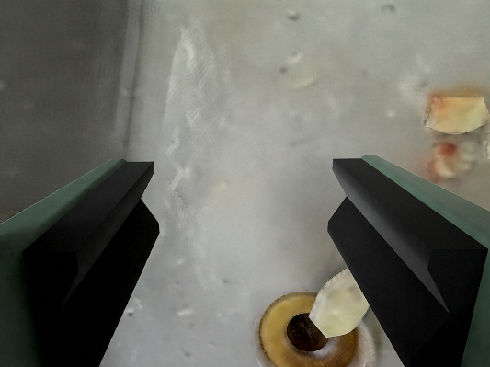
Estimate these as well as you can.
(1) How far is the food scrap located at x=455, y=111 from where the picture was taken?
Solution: 160 mm
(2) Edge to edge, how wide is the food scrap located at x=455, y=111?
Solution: 17 mm
